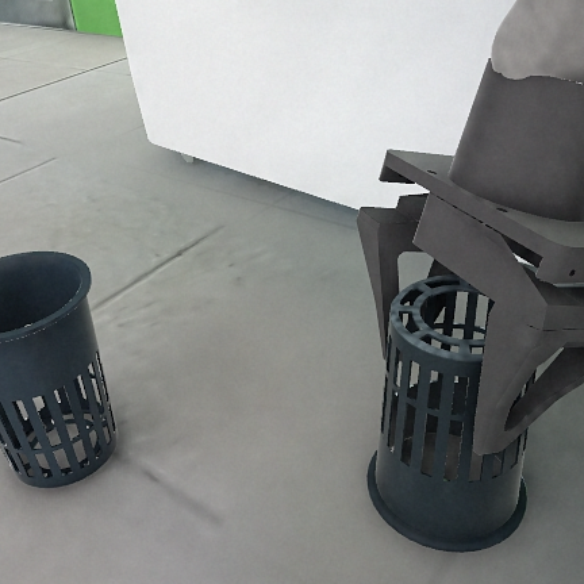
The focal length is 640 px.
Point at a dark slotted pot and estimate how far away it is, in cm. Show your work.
Position in the image: (419, 502)
Edges: (445, 551), (450, 274)
Size in the image = sqrt((450 - 445)^2 + (551 - 274)^2) = 277 px
Physical size: about 13.1 cm
Depth = focal length * physical size / size in the image = 640 * 13.1 / 277 = 30.3 cm
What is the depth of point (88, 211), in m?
0.649
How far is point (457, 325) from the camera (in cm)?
31.4
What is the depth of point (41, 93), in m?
1.043
